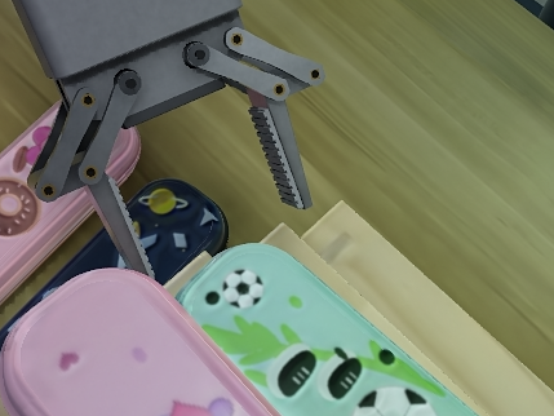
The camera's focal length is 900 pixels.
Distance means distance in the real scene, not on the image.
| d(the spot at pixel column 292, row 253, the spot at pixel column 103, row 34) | 19.9 cm |
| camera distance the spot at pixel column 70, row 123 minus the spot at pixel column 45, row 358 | 6.0 cm |
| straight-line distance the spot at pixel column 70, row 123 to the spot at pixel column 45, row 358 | 11.1 cm |
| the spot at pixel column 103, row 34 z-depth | 39.2 cm |
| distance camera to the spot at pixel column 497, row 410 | 56.8 cm |
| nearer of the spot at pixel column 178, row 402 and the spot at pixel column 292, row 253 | the spot at pixel column 178, row 402 |
